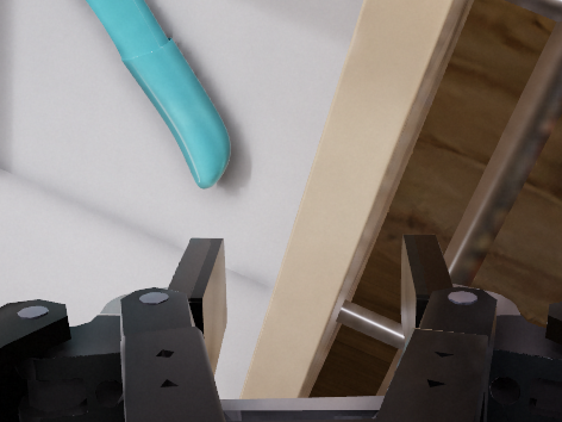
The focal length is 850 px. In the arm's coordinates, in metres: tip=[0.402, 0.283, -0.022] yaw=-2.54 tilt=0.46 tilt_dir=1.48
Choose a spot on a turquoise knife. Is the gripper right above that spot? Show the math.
Turquoise knife: at (164, 93)
Going straight down, the gripper lands at: (348, 211)
Offset right in the image: about -0.094 m
Offset up in the image: about -0.023 m (measured in the arm's xy plane; from this camera angle, the point appears above the landing spot)
Image right, in the arm's axes = (cos(yaw), sin(yaw)) = (cos(-2.54), sin(-2.54)) = (-0.824, -0.566)
Image up, in the arm's axes = (-sin(yaw), cos(yaw)) = (0.566, -0.824)
Move = offset right * image right + offset up * image up = -0.094 * (-0.824, -0.566) + (-0.023) * (0.566, -0.824) = (0.064, 0.072) m
Goal = tip + move = (0.402, 0.283) + (0.064, 0.072) = (0.466, 0.355) m
Distance to move = sqrt(0.064^2 + 0.072^2) = 0.096 m
Lined up (within 0.02 m)? 0.096 >= 0.02, so no
